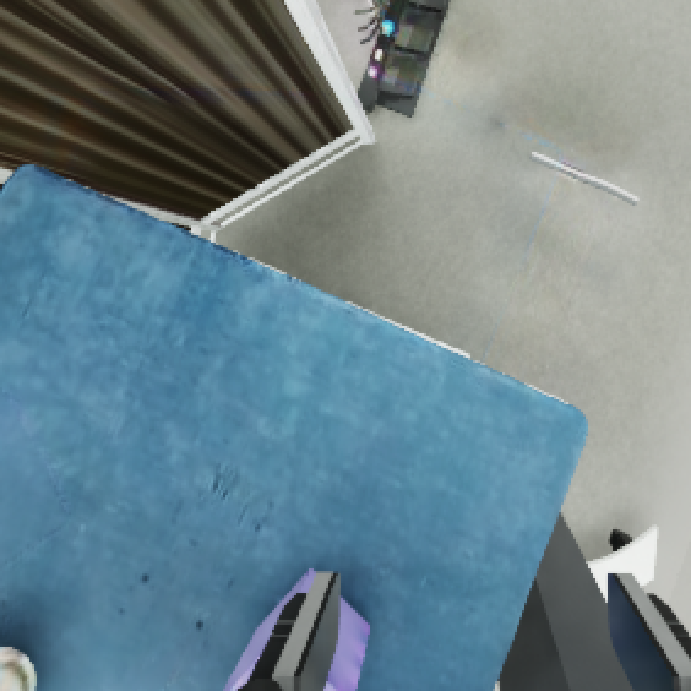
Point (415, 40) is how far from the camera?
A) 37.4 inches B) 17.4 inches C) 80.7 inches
A

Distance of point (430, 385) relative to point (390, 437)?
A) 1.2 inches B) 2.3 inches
B

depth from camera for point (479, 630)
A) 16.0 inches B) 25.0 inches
A

